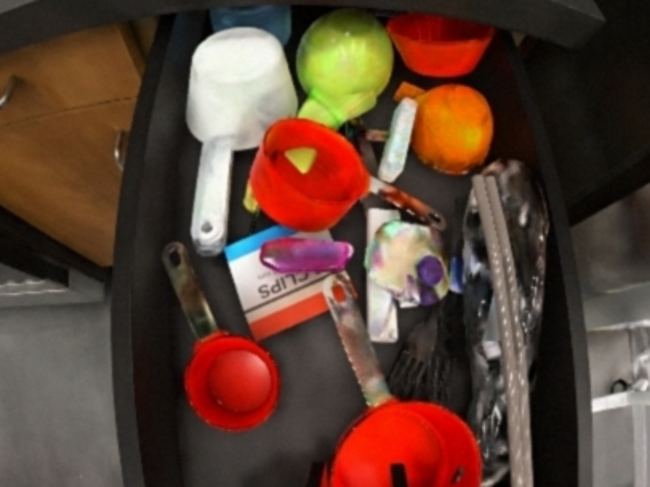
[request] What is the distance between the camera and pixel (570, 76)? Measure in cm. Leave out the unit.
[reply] 26.2
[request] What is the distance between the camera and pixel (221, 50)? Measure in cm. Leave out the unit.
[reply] 24.6
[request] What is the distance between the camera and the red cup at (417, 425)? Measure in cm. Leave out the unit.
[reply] 24.4
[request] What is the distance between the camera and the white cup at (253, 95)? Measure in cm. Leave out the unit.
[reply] 24.9
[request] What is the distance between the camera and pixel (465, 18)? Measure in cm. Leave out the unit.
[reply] 23.4
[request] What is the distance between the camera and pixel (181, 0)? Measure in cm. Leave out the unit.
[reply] 21.1
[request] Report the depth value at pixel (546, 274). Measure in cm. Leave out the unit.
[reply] 23.0
